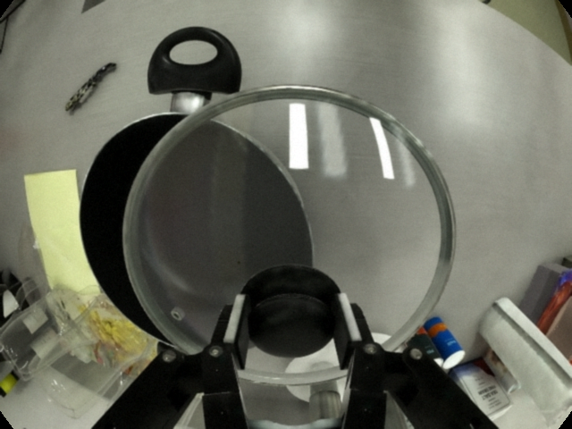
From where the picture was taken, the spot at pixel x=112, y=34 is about 0.22 metres away.
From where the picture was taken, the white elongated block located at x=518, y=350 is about 0.22 metres away.
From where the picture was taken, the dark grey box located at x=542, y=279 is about 0.28 metres away.
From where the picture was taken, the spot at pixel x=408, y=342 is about 0.31 metres away.
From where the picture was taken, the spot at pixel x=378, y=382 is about 0.06 metres away.
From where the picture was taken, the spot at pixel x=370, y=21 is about 0.21 metres away.
